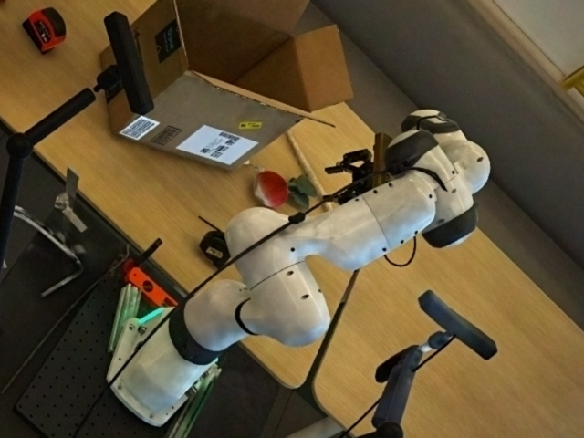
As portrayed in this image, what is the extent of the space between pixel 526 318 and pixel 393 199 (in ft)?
4.55

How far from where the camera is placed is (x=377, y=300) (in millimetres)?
3282

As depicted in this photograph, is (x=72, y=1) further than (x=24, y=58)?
Yes

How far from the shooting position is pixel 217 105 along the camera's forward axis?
9.521 ft

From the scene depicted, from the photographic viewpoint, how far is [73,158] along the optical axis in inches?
111.39

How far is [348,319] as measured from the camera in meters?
3.18

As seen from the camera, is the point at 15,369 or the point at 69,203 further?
the point at 69,203

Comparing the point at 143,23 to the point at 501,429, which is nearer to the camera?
the point at 143,23

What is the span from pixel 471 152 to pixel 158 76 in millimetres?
687

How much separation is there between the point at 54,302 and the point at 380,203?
0.64 metres

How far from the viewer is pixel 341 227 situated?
7.821 feet

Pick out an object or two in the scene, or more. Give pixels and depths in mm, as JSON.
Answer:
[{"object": "plush toy", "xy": [269, 192], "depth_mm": 3131}, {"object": "spirit level", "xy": [153, 297], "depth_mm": 2700}]

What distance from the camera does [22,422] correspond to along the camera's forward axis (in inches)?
94.47

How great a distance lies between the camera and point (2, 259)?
2.30m

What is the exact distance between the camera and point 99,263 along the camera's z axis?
270.0cm

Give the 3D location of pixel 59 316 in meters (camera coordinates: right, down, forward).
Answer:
(-0.424, 0.178, 2.570)

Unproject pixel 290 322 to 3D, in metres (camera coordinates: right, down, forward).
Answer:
(-0.002, 0.174, 2.370)

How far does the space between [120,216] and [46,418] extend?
55.1 centimetres
